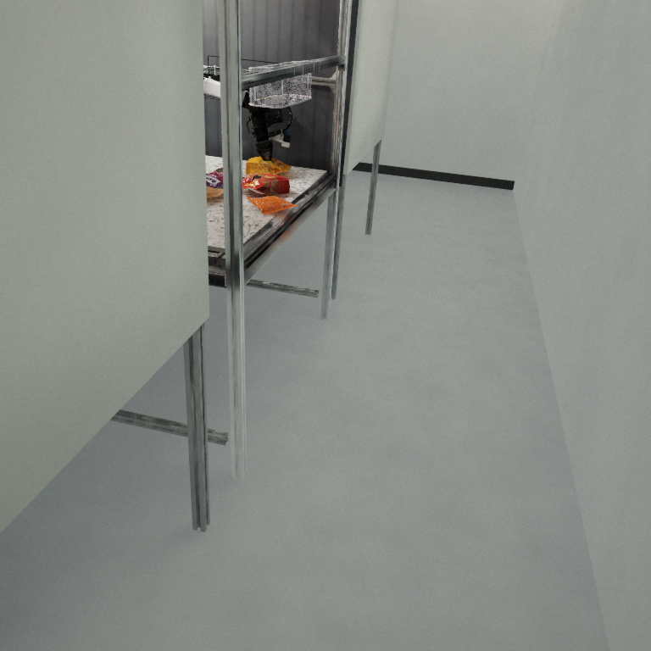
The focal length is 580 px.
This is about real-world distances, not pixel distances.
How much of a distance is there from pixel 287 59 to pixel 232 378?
4.915ft

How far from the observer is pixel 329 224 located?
2.716 metres

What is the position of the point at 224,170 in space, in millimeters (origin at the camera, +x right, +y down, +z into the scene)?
(-251, -383, 1426)

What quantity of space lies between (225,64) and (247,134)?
4.499 feet

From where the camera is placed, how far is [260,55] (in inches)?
97.61

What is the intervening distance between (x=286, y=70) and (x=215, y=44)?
3.362ft

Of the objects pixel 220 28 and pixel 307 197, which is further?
pixel 307 197

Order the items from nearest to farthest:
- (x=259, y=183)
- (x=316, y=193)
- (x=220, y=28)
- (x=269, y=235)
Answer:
(x=220, y=28), (x=269, y=235), (x=259, y=183), (x=316, y=193)

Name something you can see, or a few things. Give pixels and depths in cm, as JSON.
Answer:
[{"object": "red snack bag", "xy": [254, 183], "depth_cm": 213.6}, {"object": "white mesh basket", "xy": [254, 90], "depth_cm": 179.6}, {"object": "orange snack bag", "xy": [266, 208], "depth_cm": 195.0}]

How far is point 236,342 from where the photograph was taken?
1666mm

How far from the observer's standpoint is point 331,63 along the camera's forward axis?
2.198m

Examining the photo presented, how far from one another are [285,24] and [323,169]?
0.611 m

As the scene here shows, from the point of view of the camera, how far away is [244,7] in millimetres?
2407

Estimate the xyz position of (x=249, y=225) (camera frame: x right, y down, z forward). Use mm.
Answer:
(-242, -320, 1834)

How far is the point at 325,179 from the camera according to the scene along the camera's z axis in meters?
2.502

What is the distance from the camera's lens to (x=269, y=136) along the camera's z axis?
2.393 meters

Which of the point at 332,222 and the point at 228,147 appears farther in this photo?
the point at 332,222
